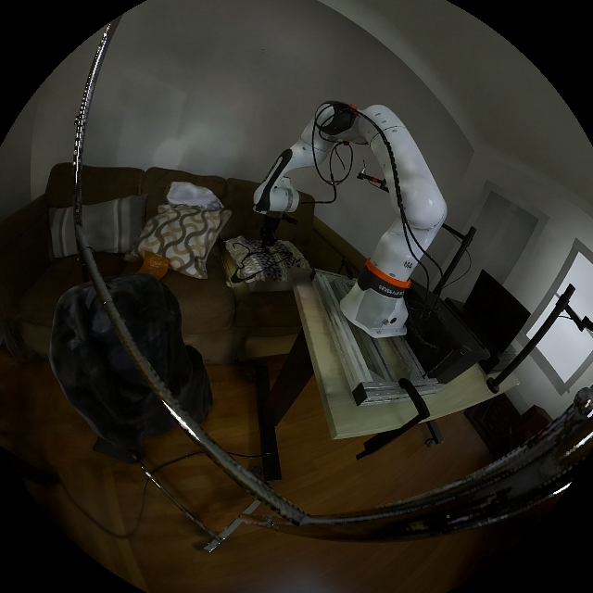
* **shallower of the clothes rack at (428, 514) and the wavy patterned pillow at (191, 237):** clothes rack
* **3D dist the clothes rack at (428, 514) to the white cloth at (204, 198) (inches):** 53.8
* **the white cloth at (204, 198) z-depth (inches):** 44.2
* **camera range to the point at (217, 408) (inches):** 38.9
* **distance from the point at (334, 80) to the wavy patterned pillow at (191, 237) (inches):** 64.0
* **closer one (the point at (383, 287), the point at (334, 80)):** point at (383, 287)
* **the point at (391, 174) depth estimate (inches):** 16.7
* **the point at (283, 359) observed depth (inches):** 55.3
